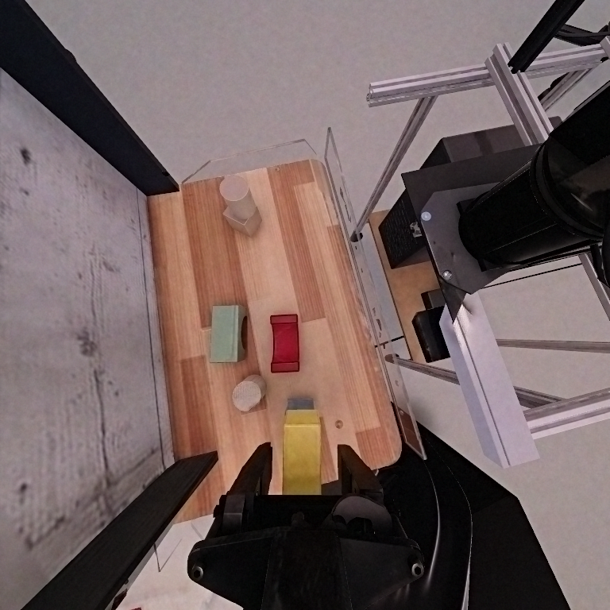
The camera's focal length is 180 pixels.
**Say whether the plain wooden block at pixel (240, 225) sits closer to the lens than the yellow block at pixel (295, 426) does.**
no

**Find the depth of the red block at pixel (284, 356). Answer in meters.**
The z-distance from the camera to the red block at pixel (284, 356) is 0.199 meters.

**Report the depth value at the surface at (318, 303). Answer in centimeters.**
Relative to the camera, the surface at (318, 303) sits at a depth of 22.6 centimeters.

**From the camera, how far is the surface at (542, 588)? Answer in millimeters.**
The camera is separated from the surface at (542, 588) by 226 millimeters.

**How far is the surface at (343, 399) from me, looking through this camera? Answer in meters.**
Along the camera's viewing axis, the surface at (343, 399) is 0.209 meters out.

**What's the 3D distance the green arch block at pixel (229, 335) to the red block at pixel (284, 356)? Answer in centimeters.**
As the crow flies, the green arch block at pixel (229, 335) to the red block at pixel (284, 356) is 6.2 centimeters.

